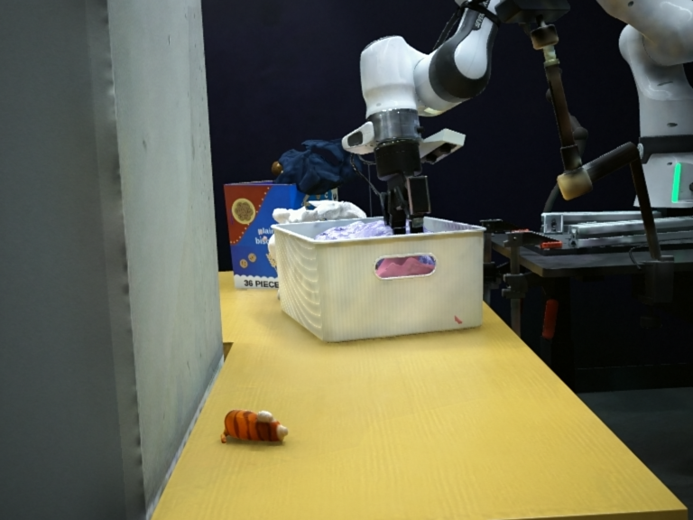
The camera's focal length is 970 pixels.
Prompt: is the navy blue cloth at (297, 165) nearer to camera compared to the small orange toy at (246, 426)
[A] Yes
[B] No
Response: B

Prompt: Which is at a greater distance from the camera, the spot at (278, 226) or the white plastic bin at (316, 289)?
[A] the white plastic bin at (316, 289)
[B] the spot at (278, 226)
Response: B

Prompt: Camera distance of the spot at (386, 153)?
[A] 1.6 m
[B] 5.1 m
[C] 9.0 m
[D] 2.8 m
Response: A

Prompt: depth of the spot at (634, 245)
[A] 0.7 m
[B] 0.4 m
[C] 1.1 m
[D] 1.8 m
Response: D

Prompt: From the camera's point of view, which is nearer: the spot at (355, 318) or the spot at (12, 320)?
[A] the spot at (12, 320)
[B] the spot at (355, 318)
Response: A

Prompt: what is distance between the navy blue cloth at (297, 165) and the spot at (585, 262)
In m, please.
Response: 0.7 m

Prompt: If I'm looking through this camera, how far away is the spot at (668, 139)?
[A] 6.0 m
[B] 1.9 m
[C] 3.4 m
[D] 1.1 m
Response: B

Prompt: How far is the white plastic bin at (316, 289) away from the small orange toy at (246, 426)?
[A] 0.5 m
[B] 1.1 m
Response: A

